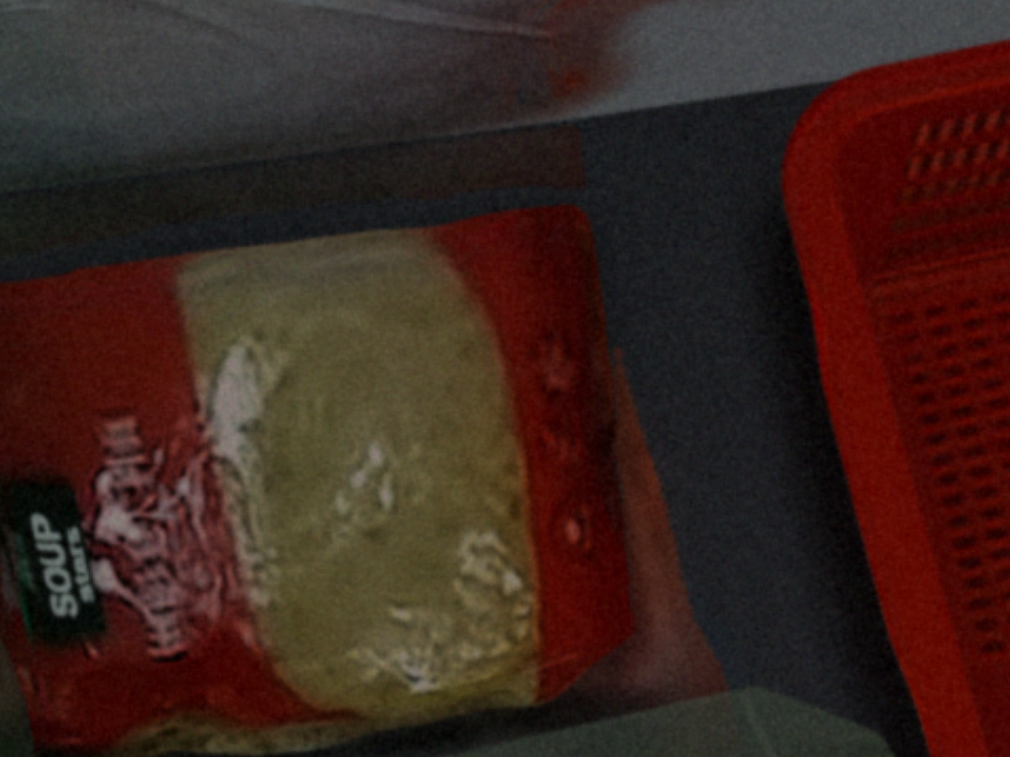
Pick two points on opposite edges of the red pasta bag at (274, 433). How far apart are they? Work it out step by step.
True size ≈ 16.7 cm
Edge pixels: (249, 247), (317, 750)
Apparent size = √((317 − 249)² + (750 − 247)²) = 508 px
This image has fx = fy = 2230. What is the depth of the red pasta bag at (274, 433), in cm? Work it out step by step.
Distance = focal length × true size / apparent size = 2230 × 16.7 / 508 = 73.3 cm
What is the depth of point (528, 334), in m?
0.725
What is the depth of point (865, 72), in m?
0.660
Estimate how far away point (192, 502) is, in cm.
70.6
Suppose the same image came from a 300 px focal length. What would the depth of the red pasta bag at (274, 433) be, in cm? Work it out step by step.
Distance = focal length × true size / apparent size = 300 × 16.7 / 508 = 9.9 cm
